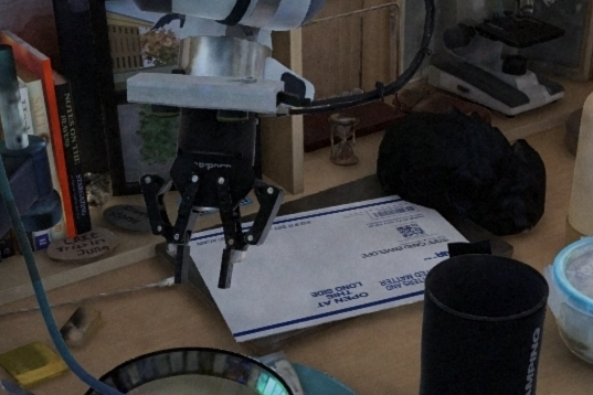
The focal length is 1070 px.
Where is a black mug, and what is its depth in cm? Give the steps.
Pixel: (477, 369)
Opposite edges: (420, 349), (538, 364)
Size in pixels = sqrt((538 - 420)^2 + (364 - 349)^2) = 119 px
Actual size ≈ 10.0 cm
Depth = focal length * actual size / size in pixels = 1070 * 10.0 / 119 = 89.9 cm
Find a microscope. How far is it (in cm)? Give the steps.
Pixel: (470, 39)
Opposite edges: (444, 30), (565, 30)
Size in pixels = 565 - 444 = 121 px
Actual size ≈ 17.4 cm
Depth = focal length * actual size / size in pixels = 1070 * 17.4 / 121 = 153.9 cm
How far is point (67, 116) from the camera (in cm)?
124.8
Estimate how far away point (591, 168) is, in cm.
118.0
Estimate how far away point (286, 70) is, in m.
1.002
